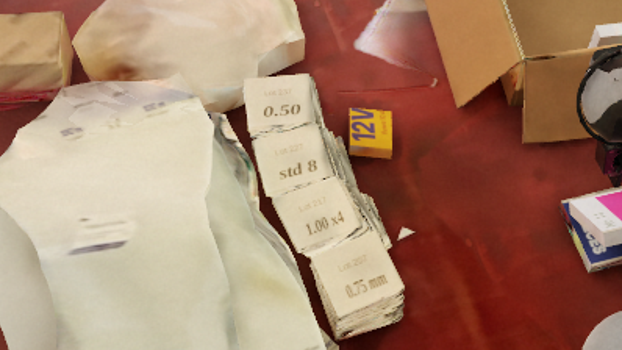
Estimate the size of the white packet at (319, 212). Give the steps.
True span ≈ 8.9 cm
Edges: (284, 226), (350, 201)
Apparent span = √((350 - 284)² + (226 - 201)²) = 71 px
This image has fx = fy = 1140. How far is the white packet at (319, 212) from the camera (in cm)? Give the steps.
Distance from the camera = focal length · true span / apparent span = 1140 · 8.9 / 71 = 142.9 cm
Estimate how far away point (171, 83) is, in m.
1.523
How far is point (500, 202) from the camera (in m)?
1.545
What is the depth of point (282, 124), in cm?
151.2
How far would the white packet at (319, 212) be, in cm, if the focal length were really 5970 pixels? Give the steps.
Distance from the camera = focal length · true span / apparent span = 5970 · 8.9 / 71 = 748.4 cm
